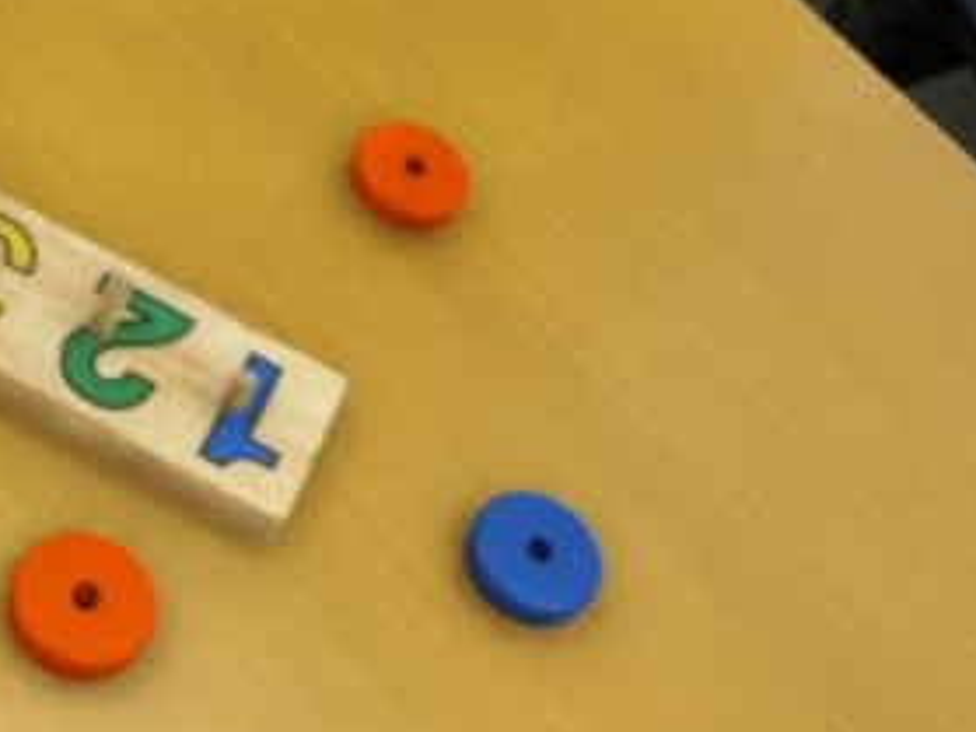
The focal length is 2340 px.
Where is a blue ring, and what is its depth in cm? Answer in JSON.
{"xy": [508, 520], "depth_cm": 63.0}
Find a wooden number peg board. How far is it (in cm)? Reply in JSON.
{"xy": [47, 355], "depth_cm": 61.8}
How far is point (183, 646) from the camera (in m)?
0.586
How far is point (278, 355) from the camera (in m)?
0.641
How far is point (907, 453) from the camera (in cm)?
70.4
